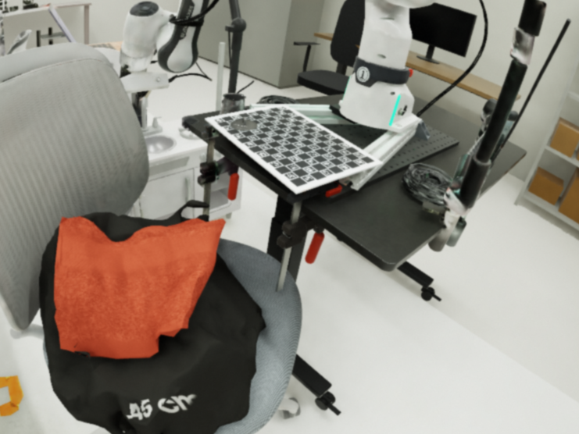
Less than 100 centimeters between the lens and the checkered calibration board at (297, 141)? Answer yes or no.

yes

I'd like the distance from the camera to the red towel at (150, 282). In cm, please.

around 48.3 centimeters

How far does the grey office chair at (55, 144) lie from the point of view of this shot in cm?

around 55.8 centimeters

